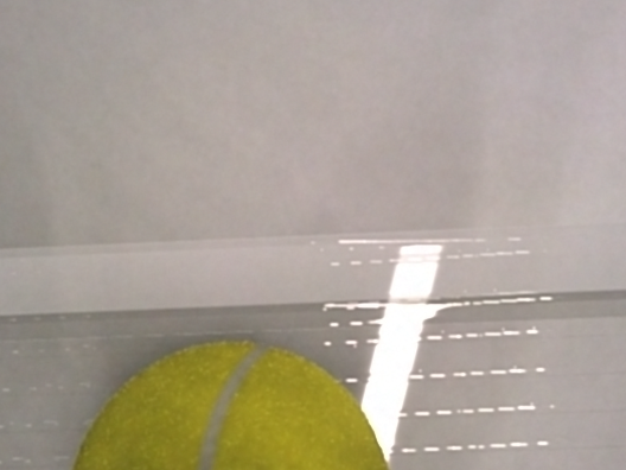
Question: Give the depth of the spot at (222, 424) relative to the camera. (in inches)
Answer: 4.7

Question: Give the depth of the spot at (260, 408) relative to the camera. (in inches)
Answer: 4.8

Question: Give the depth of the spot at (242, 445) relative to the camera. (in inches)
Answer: 4.6

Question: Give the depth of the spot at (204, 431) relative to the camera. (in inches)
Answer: 4.6

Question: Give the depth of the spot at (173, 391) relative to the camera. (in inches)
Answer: 4.9

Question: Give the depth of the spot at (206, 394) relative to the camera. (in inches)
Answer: 4.8

